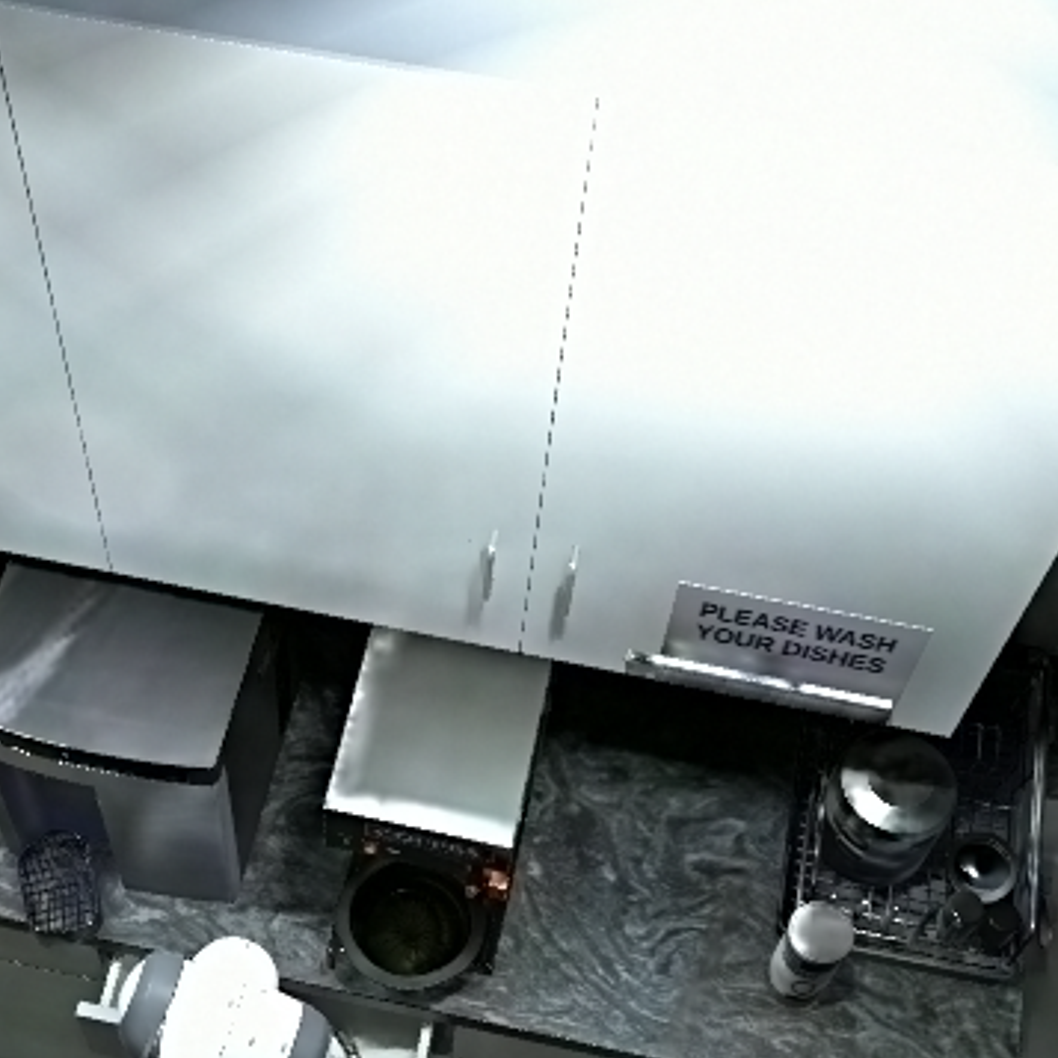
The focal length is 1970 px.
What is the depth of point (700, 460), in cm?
184.7
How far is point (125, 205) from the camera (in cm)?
171.7
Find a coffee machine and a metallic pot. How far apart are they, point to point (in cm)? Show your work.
Coffee machine: at (451, 763), depth ≈ 219.3 cm
Metallic pot: at (893, 774), depth ≈ 240.8 cm
Difference in the image plane ≈ 55.1 cm
Depth difference = 240.8 − 219.3 = 21.5 cm
Straight-line distance = √(difference in the image plane² + depth difference²) = √(55.1² + 21.5²) = 59.1 cm
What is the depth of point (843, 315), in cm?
162.8
